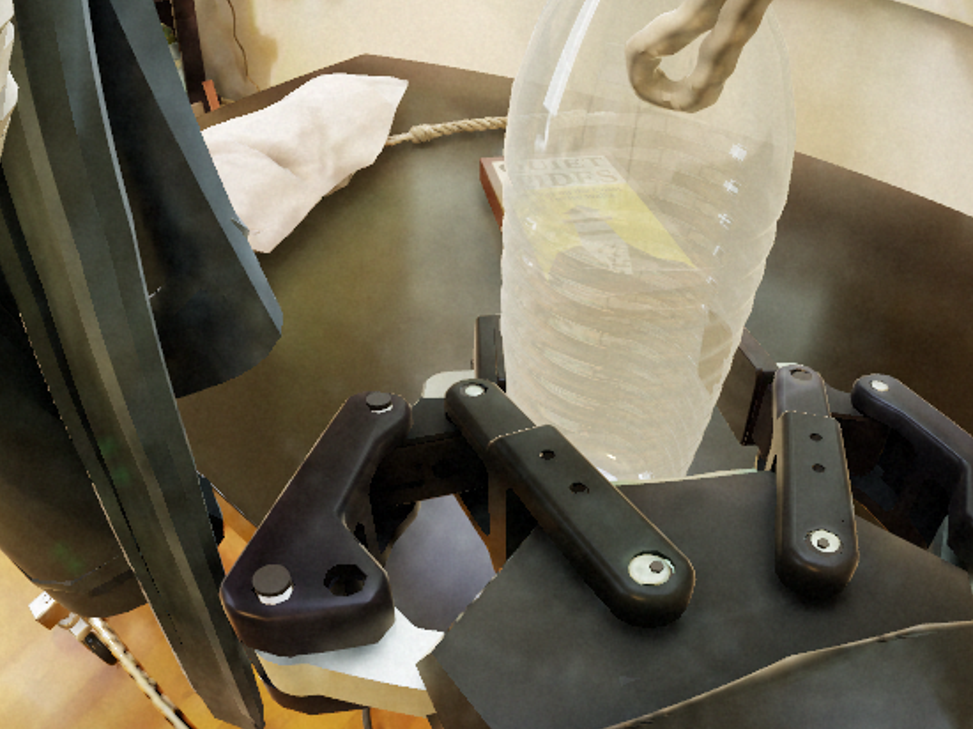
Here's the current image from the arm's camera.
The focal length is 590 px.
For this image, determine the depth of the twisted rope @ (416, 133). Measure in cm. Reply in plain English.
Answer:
The camera sees the twisted rope @ (416, 133) at a depth of 50.6 centimetres.
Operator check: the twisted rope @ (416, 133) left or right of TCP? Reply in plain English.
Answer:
Relative to my fingers, the twisted rope @ (416, 133) is on my left.
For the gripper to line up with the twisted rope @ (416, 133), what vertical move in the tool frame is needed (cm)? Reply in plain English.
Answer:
In the gripper's own frame, the twisted rope @ (416, 133)'s up/down displacement from the approach line is 1.2 centimetres up.
